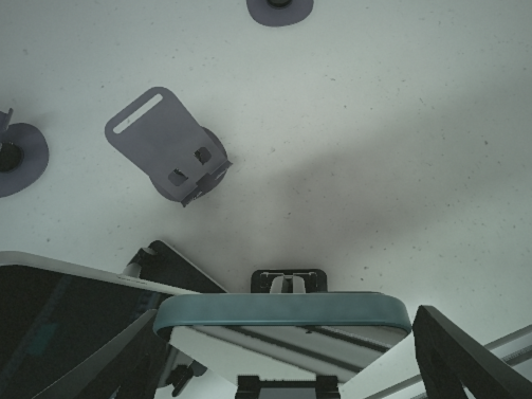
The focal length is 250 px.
[INFO] approx. length of the round dark phone stand at 183,160: 104 millimeters.
[INFO] the round dark phone stand at 183,160 vs the phone at 276,326 nearer: The phone.
[INFO] the round dark phone stand at 183,160 width estimate: 58 millimeters.
